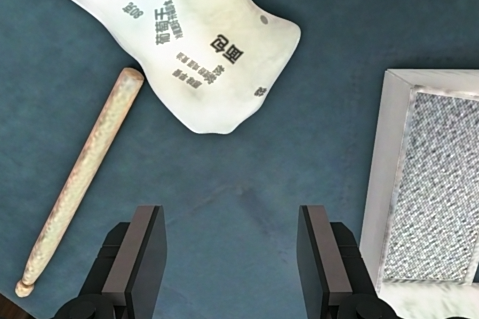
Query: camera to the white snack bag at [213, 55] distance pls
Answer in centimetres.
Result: 25.7 centimeters
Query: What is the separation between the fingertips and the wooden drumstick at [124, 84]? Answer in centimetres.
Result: 18.0 centimeters
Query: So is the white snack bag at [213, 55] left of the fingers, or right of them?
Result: Left
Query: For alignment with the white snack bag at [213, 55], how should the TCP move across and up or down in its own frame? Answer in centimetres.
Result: 1.4 centimeters left / 1.7 centimeters up
